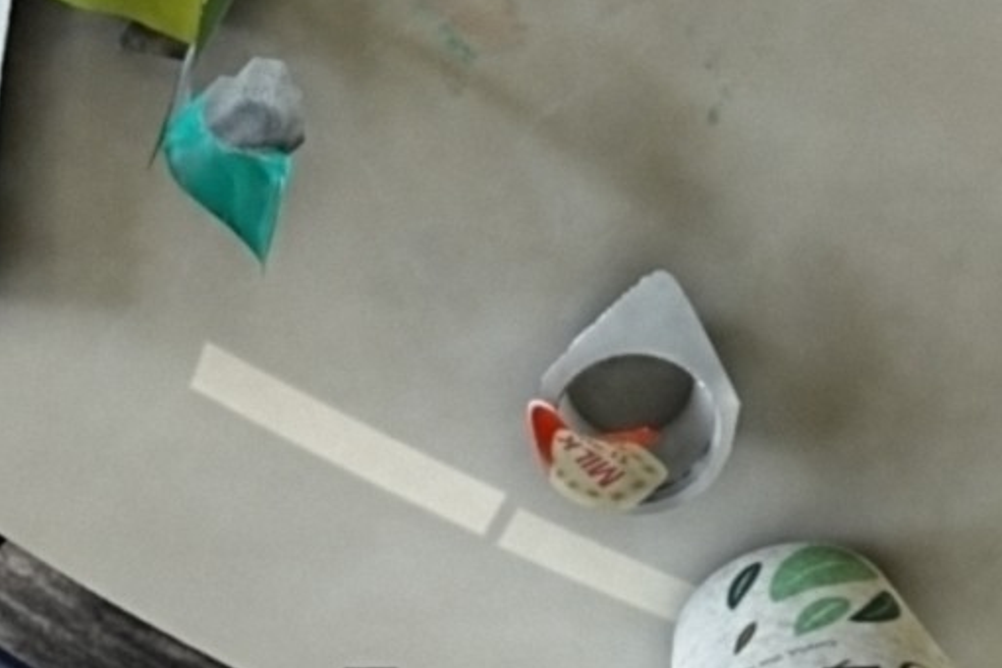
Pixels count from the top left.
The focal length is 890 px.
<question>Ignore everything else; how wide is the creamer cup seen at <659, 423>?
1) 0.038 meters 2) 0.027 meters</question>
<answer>1</answer>
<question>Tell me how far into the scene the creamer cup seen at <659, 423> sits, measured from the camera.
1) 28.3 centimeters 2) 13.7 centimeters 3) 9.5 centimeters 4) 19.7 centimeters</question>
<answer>4</answer>
